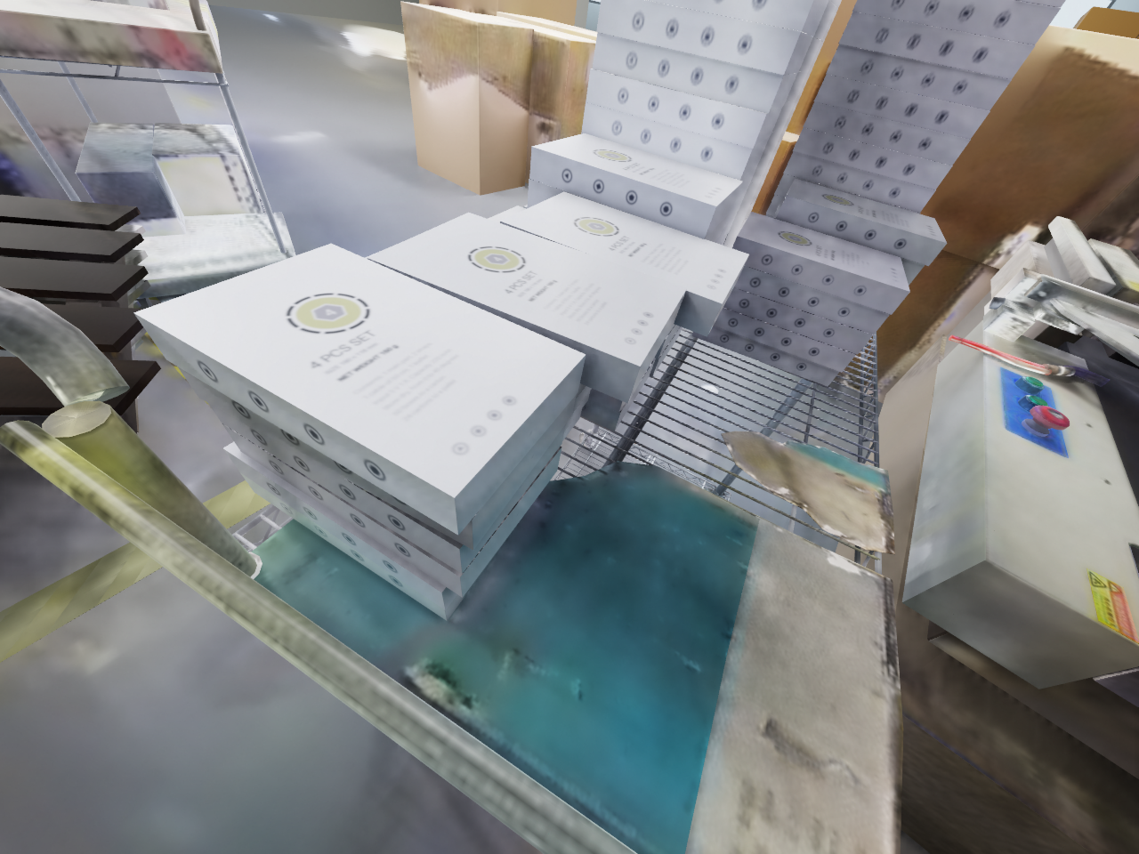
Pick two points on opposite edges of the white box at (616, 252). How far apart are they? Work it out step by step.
Physical size ≈ 19.3 cm
Edges: (515, 213), (729, 296)
Apparent size = sqrt((729 - 515)^2 + (296 - 213)^2) = 230 px
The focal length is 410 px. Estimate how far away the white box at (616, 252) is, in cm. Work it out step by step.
Depth = focal length * physical size / apparent size = 410 * 19.3 / 230 = 34.4 cm
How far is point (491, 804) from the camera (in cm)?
11.1
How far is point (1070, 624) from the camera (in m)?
0.374
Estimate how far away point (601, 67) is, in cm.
43.3
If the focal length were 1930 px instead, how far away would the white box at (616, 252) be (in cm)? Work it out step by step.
Depth = focal length * physical size / apparent size = 1930 * 19.3 / 230 = 162.0 cm
